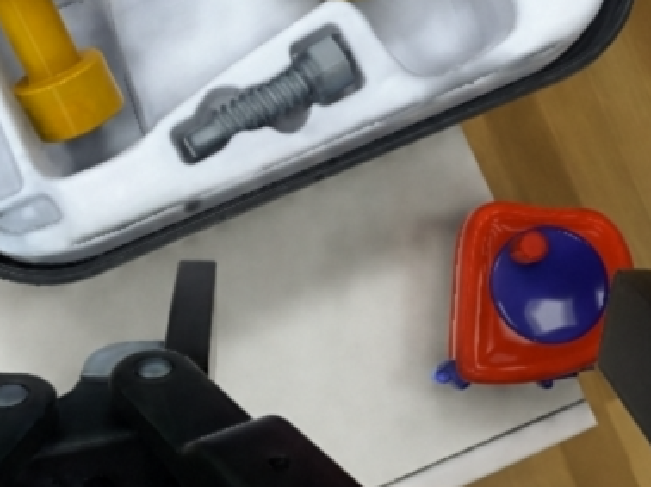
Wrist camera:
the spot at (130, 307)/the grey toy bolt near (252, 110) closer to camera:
the grey toy bolt near (252, 110)
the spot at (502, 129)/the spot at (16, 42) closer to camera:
the spot at (16, 42)
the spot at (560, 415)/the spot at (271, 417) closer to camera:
the spot at (271, 417)
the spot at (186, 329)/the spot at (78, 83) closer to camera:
the spot at (186, 329)
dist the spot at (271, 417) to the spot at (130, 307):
7.5 inches
